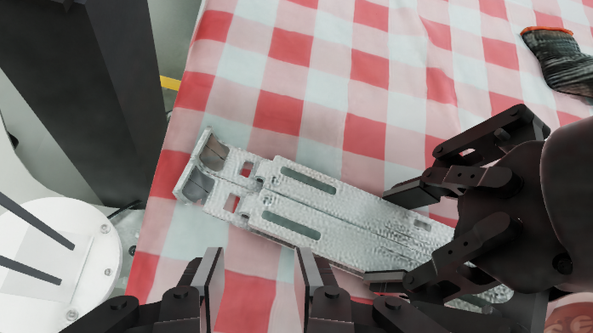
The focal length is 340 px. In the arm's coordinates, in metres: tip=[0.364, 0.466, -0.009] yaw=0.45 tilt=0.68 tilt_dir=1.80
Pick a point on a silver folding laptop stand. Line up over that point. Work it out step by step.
Silver folding laptop stand: at (272, 201)
Spot straight below the gripper: (239, 293)
Gap right in the image ≈ 0.020 m
Gap up in the image ≈ 0.062 m
Image right, in the arm's axes = (cos(yaw), sin(yaw)) = (cos(0.45), sin(0.45)) = (0.900, 0.435)
Image up, in the arm's axes = (-sin(yaw), cos(yaw)) = (-0.435, 0.900)
Move = gap right · image right + gap up · image up = 0.020 · (0.900, 0.435) + 0.062 · (-0.435, 0.900) = (-0.009, 0.065) m
Target = tip + move = (0.364, 0.466) + (-0.009, 0.065) = (0.355, 0.531) m
Length of the move = √((-0.009)² + 0.065²) = 0.066 m
Lined up before moving (within 0.02 m)? 0.066 ≥ 0.02, so no
